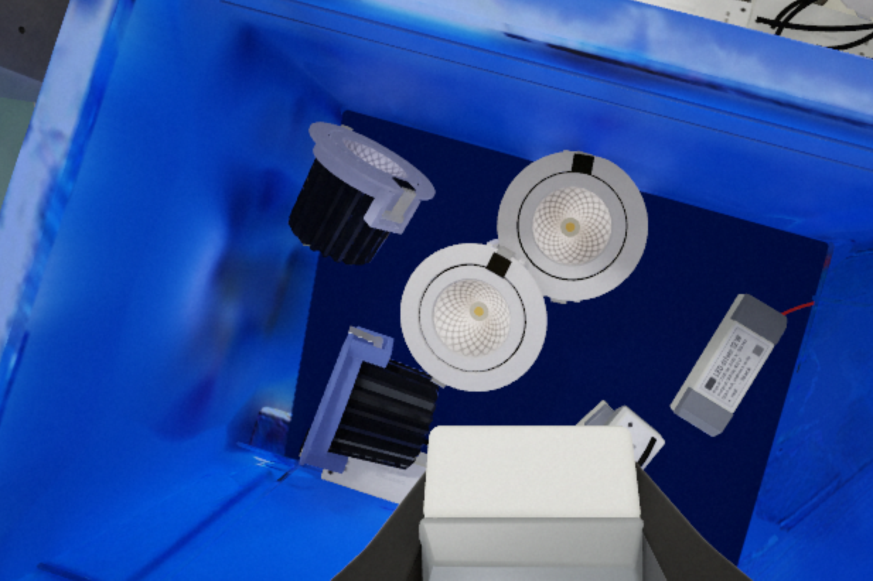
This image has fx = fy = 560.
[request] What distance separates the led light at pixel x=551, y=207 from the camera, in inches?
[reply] 13.4 inches.
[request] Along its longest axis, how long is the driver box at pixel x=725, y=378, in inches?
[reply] 3.6 inches.
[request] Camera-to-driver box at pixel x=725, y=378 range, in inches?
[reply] 14.3 inches.
